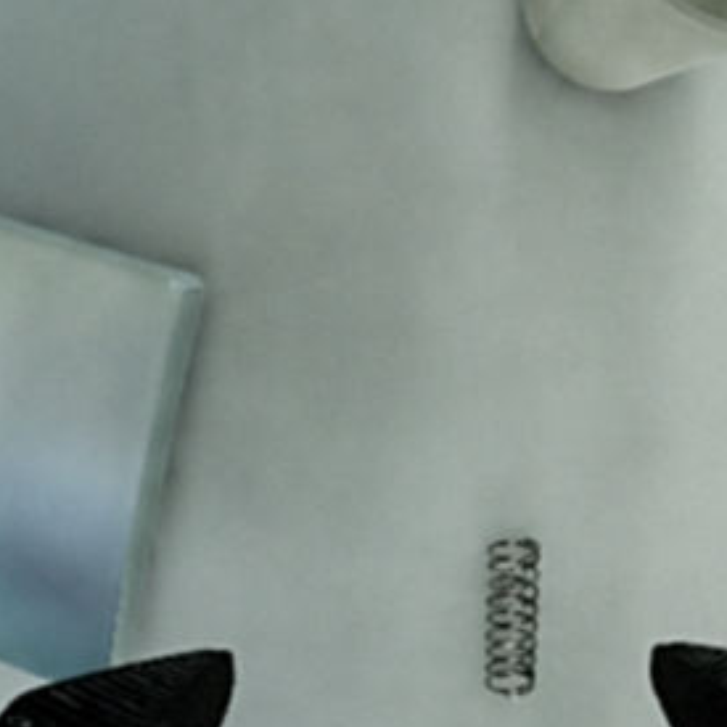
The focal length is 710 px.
What's farther from the viewpoint: the surface at 183,228 or the surface at 680,646? Answer in a sentence. -> Of the surface at 183,228 and the surface at 680,646, the one sitting further away is the surface at 183,228.
Farther one, the surface at 173,363 or the surface at 1,704? Answer in a sentence. -> Between the surface at 1,704 and the surface at 173,363, the one that lies farther from the camera is the surface at 1,704.
Tell me the distance from the viewpoint to the surface at 453,199. Give it in centimetres. Answer in a sentence. -> The distance from the camera to the surface at 453,199 is 20.0 centimeters.
How far does the surface at 255,419 lie from the point of view of this shot in centimetres? Answer in a sentence. -> The z-distance from the camera to the surface at 255,419 is 20.6 centimeters.
